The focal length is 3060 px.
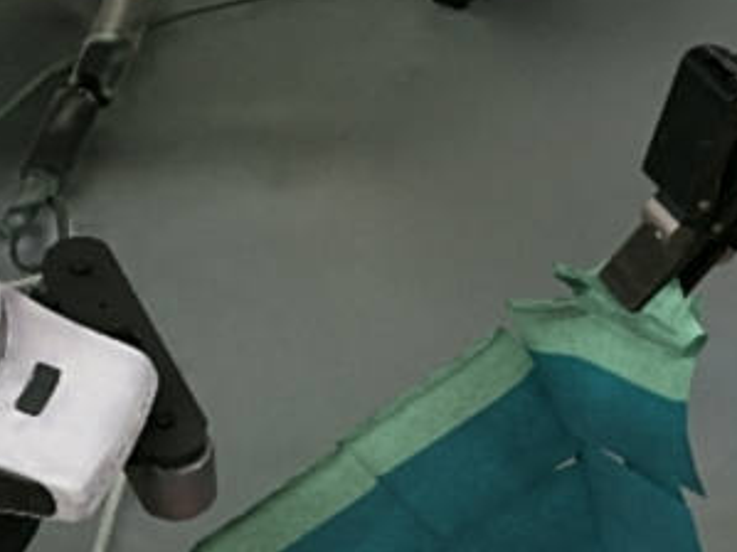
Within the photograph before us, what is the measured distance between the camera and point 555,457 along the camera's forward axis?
3.928ft

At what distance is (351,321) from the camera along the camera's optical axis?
3190 mm

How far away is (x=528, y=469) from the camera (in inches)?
47.15

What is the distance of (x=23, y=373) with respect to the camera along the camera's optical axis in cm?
102.7

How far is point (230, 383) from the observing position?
3109 mm

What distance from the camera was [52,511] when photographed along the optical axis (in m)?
1.015

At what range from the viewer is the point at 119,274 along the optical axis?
1109mm

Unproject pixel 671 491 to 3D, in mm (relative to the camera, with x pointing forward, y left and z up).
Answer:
(1166, -116, -82)

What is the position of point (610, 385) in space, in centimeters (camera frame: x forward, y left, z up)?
(114.5, -9.0, -4.1)

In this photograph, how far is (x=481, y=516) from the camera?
1.210m

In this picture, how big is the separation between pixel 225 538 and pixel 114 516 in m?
1.780

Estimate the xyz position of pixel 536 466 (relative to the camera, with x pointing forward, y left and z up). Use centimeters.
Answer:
(119.8, -6.6, -7.5)

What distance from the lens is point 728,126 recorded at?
1053 millimetres
